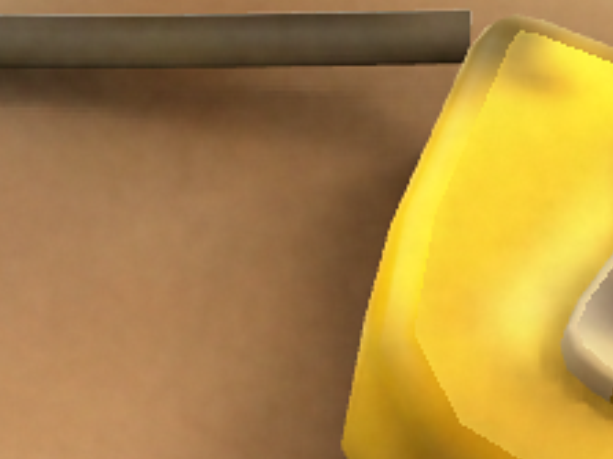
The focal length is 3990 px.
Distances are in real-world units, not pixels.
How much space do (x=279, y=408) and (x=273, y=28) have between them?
4.3 centimetres

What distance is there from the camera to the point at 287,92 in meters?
0.437

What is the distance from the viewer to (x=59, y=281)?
420 millimetres

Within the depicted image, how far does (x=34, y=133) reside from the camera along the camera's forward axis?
42.9 centimetres

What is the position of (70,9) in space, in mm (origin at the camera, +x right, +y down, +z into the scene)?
(-26, -24, 439)

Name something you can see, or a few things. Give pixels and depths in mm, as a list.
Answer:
- yellow tape measure (548,399): 392 mm

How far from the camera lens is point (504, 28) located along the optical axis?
1.366 ft

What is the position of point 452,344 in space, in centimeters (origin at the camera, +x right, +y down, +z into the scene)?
(1.4, 1.1, 39.4)

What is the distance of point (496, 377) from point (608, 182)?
2.7 centimetres

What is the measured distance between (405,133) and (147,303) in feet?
0.120

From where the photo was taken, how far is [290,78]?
43.8cm

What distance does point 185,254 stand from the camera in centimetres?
42.4

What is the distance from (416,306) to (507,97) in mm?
28

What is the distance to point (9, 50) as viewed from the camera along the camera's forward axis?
0.429 meters

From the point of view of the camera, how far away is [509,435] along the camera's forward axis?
389 millimetres
